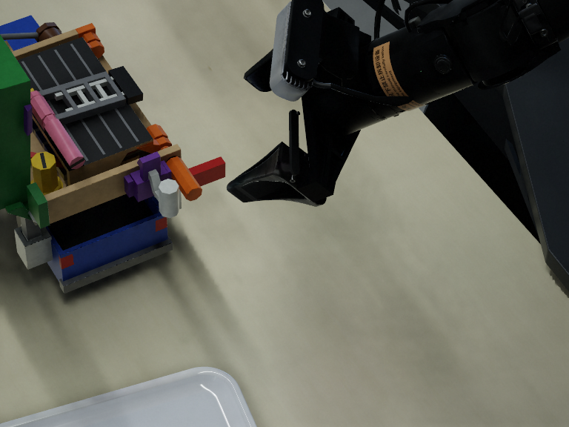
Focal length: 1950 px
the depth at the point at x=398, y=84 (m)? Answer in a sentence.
The estimated depth of the point at x=398, y=84 from the camera is 1.39 m.
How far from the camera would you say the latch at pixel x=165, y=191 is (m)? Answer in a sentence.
In camera coordinates, the latch at pixel x=165, y=191 has a depth of 1.53 m.
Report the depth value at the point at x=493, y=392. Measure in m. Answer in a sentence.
By my estimate, the point at x=493, y=392 is 1.60 m from the camera.
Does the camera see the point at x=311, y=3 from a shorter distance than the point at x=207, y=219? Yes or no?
yes
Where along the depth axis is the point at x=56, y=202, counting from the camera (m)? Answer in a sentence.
The picture puts the point at x=56, y=202 at a depth of 1.55 m.
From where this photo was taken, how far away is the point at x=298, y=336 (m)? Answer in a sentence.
The depth of the point at x=298, y=336 is 1.64 m.
